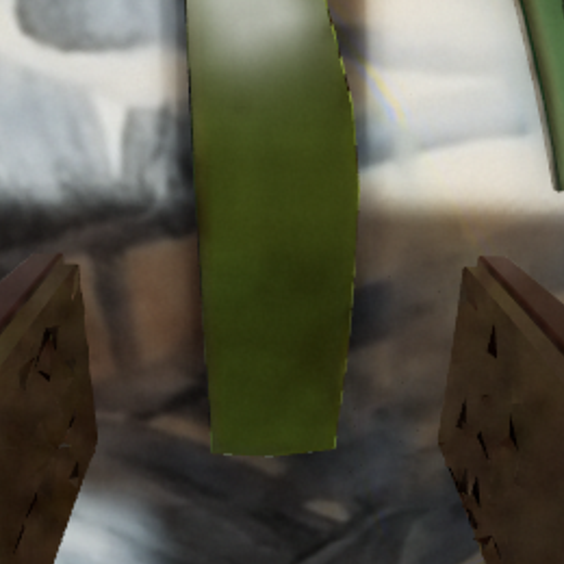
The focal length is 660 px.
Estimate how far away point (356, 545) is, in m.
0.117
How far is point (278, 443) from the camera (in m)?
0.104
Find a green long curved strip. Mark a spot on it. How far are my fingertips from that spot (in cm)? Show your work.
Where the fingertips would meet: pixel (270, 358), depth ≈ 7.1 cm
Green long curved strip: pixel (263, 348), depth ≈ 9.7 cm
Forward = object depth − fingertip depth = 9.7 − 7.1 = 2.6 cm
Right of the fingertips ≈ 0.0 cm
Down from the fingertips ≈ 0.0 cm
Total distance = √(forward² + right² + down²) = √(2.6² + 0.0² + 0.0²) = 2.6 cm
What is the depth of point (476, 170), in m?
0.092
